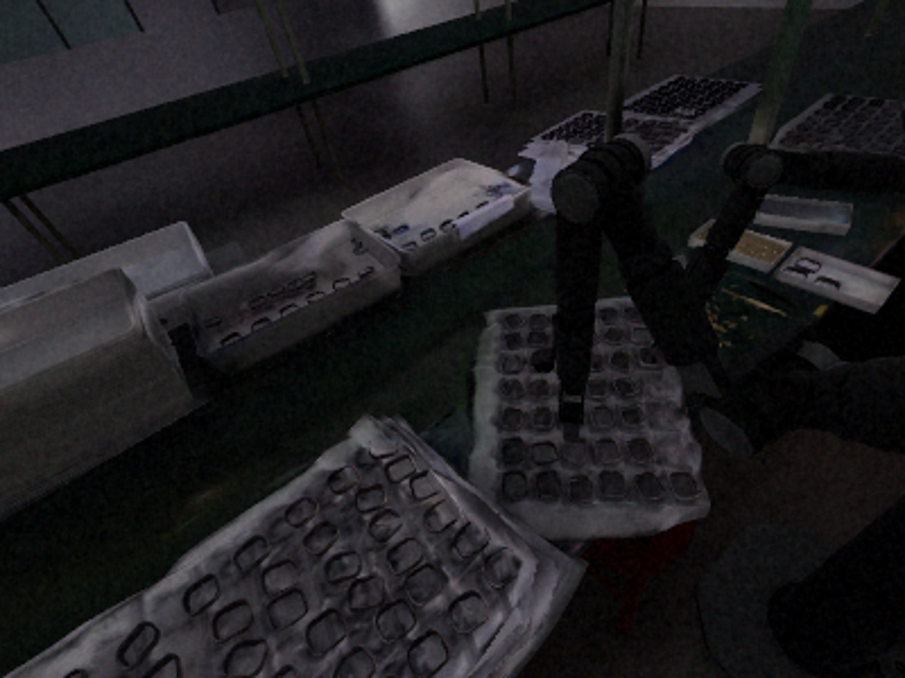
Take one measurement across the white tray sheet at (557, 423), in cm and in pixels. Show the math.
Physical size: about 39.7 cm
Edge pixels: (473, 432), (689, 410)
Size in pixels = sqrt((689 - 473)^2 + (432 - 410)^2) = 217 px
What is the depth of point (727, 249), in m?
0.716
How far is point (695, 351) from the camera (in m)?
0.451
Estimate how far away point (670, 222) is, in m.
1.262
